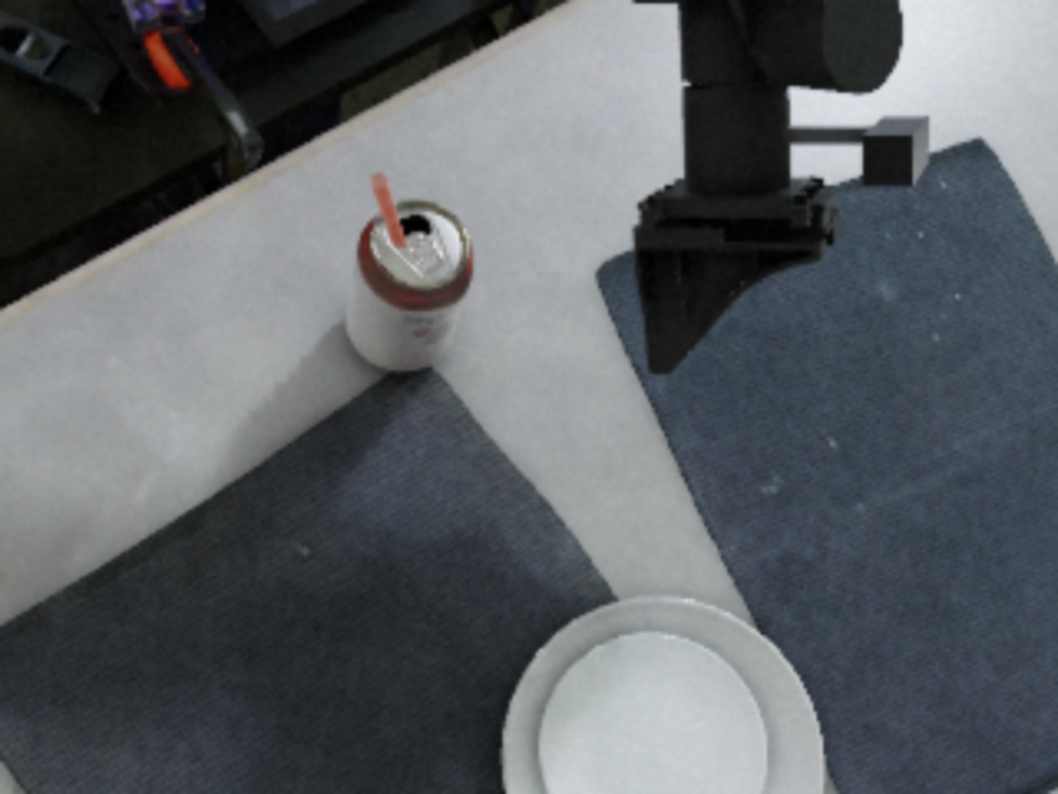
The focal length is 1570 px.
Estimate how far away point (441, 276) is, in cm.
87.7
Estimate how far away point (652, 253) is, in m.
0.843
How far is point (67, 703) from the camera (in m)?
0.863
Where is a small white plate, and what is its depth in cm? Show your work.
Location: (616, 736)
Opposite edges: (539, 750), (766, 750)
Size in the image = 766 - 539 = 227 px
Real size: about 13.8 cm
Depth = focal length * real size / size in the image = 1570 * 13.8 / 227 = 95.4 cm
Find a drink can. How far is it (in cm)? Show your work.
Location: (388, 319)
Opposite edges: (353, 275), (465, 294)
Size in the image = sqrt((465 - 353)^2 + (294 - 275)^2) = 114 px
Real size: about 6.3 cm
Depth = focal length * real size / size in the image = 1570 * 6.3 / 114 = 86.8 cm
